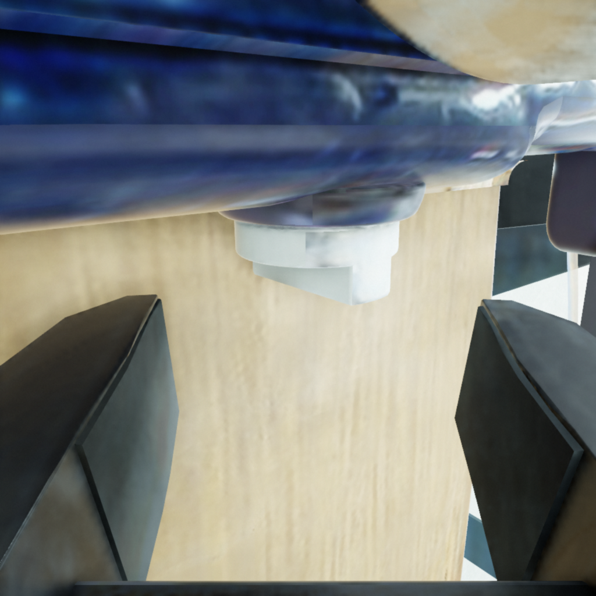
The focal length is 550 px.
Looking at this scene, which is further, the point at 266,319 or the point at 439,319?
the point at 439,319

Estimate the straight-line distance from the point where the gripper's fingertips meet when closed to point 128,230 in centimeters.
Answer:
4.2

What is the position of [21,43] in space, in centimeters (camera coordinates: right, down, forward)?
(-2.1, -2.0, 4.2)

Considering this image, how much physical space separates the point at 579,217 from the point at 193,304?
93 millimetres

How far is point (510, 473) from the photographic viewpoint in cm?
6.1

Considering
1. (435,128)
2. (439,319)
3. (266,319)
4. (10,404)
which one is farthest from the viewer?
(439,319)

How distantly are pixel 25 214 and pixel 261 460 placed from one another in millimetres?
93

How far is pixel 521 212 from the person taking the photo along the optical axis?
0.490 metres

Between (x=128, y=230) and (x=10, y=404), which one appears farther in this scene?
(x=128, y=230)

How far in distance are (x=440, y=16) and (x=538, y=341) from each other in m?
0.043

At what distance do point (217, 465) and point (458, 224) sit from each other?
0.094 meters

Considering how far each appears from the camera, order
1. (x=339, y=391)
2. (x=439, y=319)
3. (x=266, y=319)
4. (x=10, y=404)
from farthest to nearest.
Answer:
(x=439, y=319)
(x=339, y=391)
(x=266, y=319)
(x=10, y=404)

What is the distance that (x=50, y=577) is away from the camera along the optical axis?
0.140 feet

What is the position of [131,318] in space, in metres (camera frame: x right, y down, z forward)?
(-0.021, 0.003, 0.069)

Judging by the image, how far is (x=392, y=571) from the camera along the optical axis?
0.585ft

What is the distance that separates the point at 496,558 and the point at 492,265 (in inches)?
4.89

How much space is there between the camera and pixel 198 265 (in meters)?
0.107

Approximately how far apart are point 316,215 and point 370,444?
0.321 ft

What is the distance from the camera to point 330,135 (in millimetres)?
64

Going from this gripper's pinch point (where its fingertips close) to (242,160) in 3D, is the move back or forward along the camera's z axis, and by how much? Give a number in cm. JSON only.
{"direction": "back", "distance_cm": 2.4}

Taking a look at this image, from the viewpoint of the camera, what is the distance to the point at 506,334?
2.64 inches

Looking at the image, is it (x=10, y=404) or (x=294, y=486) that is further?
(x=294, y=486)

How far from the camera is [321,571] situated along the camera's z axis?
0.506 ft

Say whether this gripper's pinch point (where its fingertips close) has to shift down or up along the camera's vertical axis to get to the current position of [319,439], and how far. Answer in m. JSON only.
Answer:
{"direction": "down", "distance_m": 0.027}

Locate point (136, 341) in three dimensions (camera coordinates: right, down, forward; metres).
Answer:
(-0.019, 0.005, 0.065)

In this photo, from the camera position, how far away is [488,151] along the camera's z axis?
0.283 ft

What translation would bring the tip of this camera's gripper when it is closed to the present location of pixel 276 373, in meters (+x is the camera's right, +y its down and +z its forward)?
(-0.008, 0.008, 0.045)
